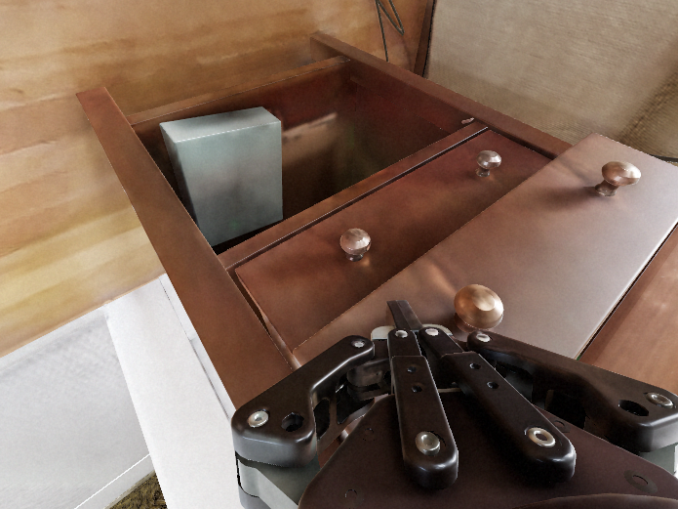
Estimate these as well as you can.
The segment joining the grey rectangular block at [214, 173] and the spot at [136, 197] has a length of 158 millimetres.
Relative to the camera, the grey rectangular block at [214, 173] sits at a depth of 437 millimetres.
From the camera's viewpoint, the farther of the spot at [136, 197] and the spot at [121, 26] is the spot at [121, 26].
